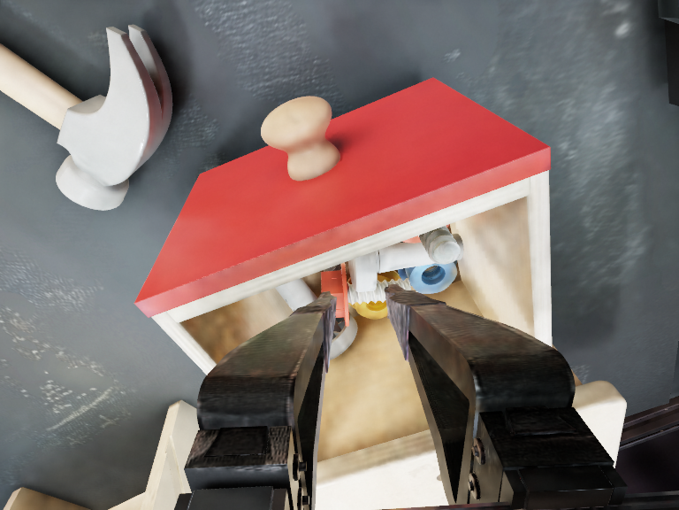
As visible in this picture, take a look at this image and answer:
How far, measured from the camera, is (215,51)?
15.6 centimetres

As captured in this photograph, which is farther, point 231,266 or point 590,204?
point 590,204

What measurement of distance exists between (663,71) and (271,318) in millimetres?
224

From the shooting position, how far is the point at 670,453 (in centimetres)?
35.5

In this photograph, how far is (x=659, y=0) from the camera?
135mm

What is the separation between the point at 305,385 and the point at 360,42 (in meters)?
0.142

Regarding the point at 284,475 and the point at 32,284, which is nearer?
the point at 284,475

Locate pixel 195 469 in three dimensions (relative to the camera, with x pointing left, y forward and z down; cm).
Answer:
(2.6, 6.8, 3.9)

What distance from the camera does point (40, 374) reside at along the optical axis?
0.830ft

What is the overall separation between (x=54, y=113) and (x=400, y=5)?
0.473 ft

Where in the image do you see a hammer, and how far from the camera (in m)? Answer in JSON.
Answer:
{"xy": [114, 125], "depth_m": 0.141}

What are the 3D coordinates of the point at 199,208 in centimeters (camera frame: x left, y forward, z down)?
(5.2, 13.8, -1.7)

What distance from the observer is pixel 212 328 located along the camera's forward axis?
0.124m

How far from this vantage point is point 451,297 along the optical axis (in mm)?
217

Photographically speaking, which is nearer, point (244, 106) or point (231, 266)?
point (231, 266)

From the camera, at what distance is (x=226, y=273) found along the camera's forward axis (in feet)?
0.322

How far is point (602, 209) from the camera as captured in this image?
0.732 ft

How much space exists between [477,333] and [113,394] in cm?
28.1
